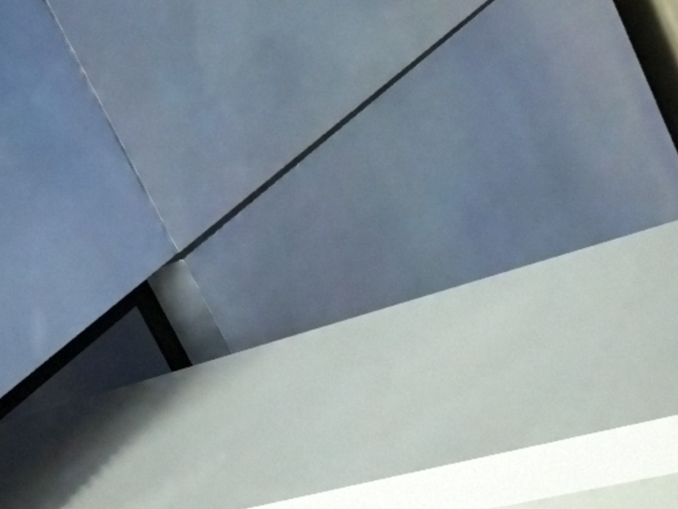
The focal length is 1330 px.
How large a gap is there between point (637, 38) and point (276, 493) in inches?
31.64

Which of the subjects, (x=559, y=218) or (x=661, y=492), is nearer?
(x=661, y=492)

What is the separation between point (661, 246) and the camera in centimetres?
34.5

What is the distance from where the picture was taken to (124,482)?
0.367m

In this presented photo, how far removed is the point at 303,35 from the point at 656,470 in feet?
1.145

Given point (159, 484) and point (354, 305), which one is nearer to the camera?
point (159, 484)

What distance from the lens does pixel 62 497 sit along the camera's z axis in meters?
0.380

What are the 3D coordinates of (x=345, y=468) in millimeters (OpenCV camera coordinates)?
(1, 49, 303)

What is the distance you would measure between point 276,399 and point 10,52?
14.3 centimetres

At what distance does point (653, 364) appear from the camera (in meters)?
0.279

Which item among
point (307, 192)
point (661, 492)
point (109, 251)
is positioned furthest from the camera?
point (307, 192)

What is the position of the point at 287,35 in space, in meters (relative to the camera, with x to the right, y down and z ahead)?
(-0.022, -0.092, 0.560)

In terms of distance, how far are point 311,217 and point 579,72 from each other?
36.4 cm

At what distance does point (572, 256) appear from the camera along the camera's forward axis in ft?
1.215

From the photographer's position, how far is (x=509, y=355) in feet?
1.057

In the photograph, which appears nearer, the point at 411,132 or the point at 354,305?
the point at 354,305

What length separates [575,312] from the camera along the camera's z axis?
1.077 ft

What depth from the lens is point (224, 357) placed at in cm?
43.8

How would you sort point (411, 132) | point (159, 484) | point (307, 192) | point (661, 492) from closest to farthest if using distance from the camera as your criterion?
point (159, 484) → point (661, 492) → point (307, 192) → point (411, 132)

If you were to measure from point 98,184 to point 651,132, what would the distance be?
582 mm

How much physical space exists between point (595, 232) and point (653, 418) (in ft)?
1.789

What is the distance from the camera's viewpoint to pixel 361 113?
0.595m

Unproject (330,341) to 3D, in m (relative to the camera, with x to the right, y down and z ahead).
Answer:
(-0.003, 0.026, 0.401)
